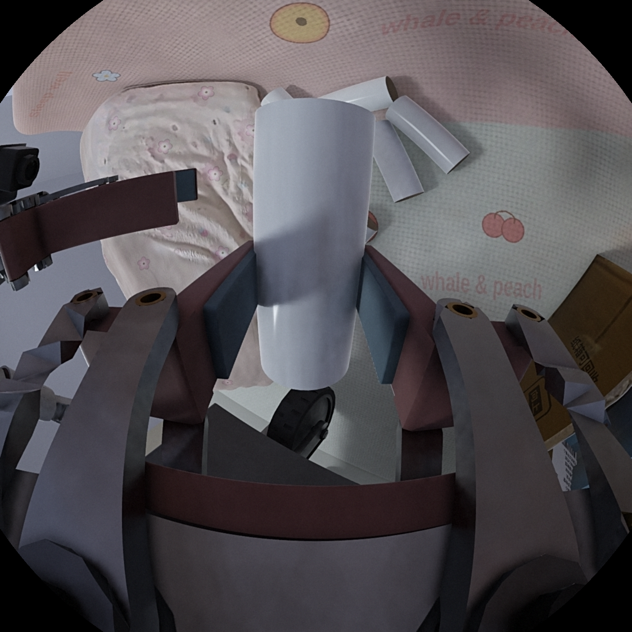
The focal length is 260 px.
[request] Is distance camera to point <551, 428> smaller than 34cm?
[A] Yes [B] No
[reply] A
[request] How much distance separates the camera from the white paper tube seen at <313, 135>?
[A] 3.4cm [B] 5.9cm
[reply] B
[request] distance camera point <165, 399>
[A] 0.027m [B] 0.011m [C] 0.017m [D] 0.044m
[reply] D
